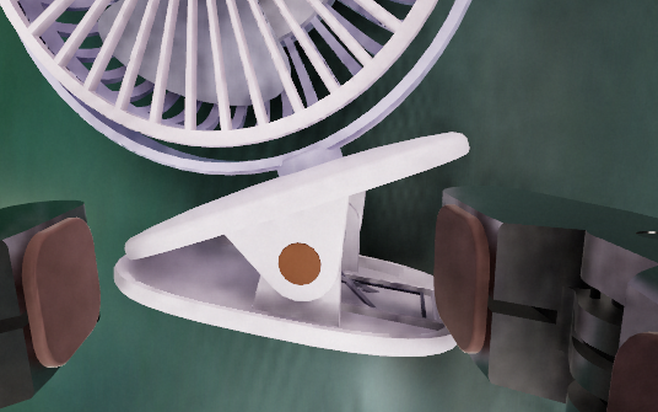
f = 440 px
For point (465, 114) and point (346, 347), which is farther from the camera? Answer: point (465, 114)
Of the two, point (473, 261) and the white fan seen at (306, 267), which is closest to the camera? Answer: point (473, 261)
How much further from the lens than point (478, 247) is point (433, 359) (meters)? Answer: approximately 0.091 meters
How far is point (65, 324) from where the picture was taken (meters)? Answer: approximately 0.092 meters
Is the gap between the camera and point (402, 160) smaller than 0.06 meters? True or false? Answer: false
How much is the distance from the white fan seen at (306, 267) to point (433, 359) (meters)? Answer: approximately 0.095 meters
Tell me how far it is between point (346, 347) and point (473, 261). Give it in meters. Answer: approximately 0.038 meters
